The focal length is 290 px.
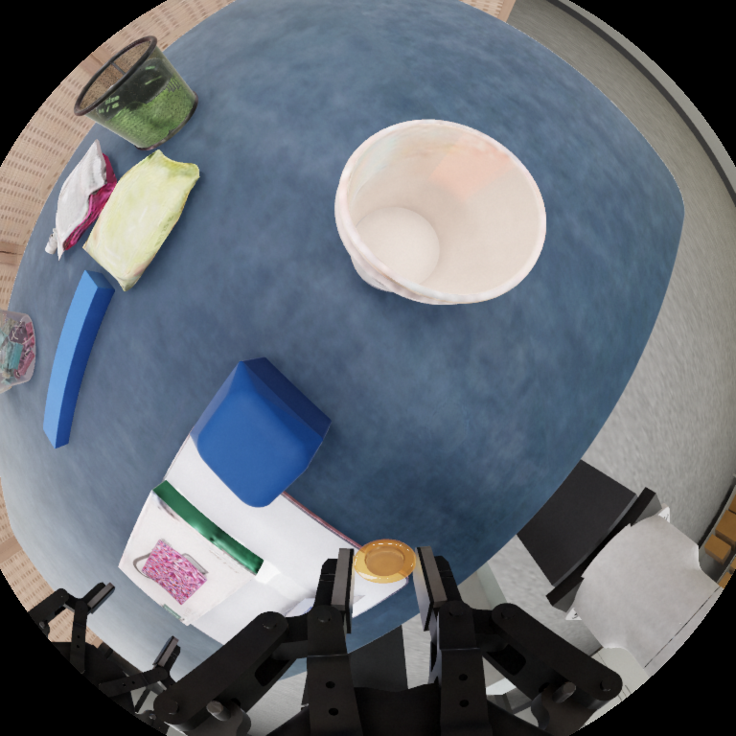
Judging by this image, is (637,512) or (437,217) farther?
(637,512)

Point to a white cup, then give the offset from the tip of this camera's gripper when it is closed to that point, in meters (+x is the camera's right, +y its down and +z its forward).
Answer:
[442,195], offset (0.031, -0.182, 0.017)

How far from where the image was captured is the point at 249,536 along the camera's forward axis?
19.7 cm

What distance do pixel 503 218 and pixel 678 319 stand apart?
177.5 centimetres

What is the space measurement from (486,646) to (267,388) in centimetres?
15.8

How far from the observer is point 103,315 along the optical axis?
0.185 meters

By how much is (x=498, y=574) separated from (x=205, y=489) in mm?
1388

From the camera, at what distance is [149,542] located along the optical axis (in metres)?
0.179

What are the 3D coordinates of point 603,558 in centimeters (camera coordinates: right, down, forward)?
(24.9, 20.1, 18.5)

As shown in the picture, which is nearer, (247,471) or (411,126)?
(411,126)

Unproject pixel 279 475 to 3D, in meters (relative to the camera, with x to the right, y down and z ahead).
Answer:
(-0.045, 0.055, 0.135)

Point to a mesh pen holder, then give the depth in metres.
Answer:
(171, 107), 0.136 metres

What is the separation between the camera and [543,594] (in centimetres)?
102.6

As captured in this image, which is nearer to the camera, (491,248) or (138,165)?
(491,248)

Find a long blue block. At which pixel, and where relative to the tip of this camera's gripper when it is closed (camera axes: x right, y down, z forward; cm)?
(68, 375), offset (-29.3, -8.6, 5.8)

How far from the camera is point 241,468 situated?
134mm

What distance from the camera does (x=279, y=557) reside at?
0.199m

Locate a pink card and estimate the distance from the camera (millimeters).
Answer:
[173,582], 183 millimeters

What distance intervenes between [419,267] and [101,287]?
0.258 metres

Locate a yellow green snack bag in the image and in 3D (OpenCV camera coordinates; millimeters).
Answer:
(148, 224), at (-156, -102, 146)

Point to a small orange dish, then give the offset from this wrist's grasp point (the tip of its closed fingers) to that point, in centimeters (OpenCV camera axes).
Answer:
[391, 563], offset (0.3, -0.4, 0.0)

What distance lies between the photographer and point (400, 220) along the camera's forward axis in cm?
16.0

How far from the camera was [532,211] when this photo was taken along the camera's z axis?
0.271ft
